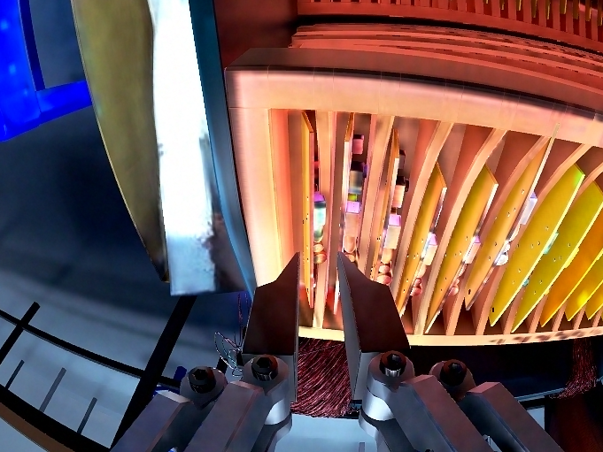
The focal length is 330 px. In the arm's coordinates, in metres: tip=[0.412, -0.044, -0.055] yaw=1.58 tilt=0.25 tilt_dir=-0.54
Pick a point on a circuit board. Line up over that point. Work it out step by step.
Circuit board: at (312, 255)
Where the gripper would land: (323, 222)
Gap right in the image ≈ -0.004 m
Gap up in the image ≈ -0.012 m
Image right, in the arm's axes = (cos(yaw), sin(yaw)) = (cos(1.58), sin(1.58)) = (-0.009, 1.000)
Image up, in the arm's axes = (-sin(yaw), cos(yaw)) = (-1.000, -0.009)
Move = gap right × image right + gap up × image up = -0.004 × (-0.009, 1.000) + (-0.012) × (-1.000, -0.009) = (0.012, -0.004) m
New position = tip + move = (0.412, -0.044) + (0.012, -0.004) = (0.424, -0.048) m
Distance to move = √(0.012² + (-0.004)²) = 0.013 m
Already lined up (within 0.02 m)? 0.013 < 0.02, so yes
